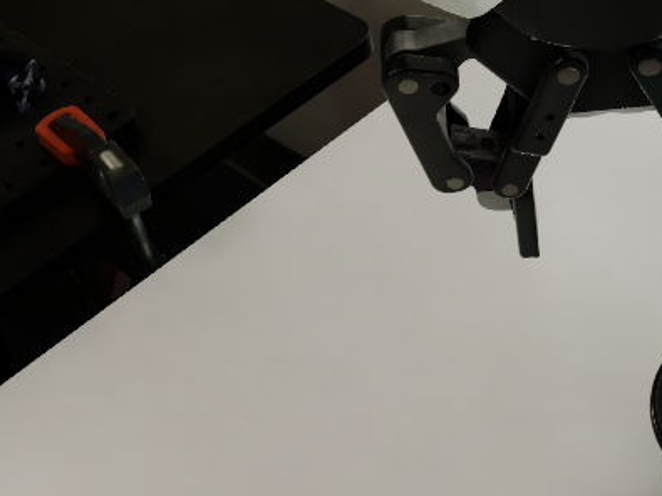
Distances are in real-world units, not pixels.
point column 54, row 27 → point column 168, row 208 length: 115 cm
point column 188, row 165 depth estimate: 85 cm
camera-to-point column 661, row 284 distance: 74 cm
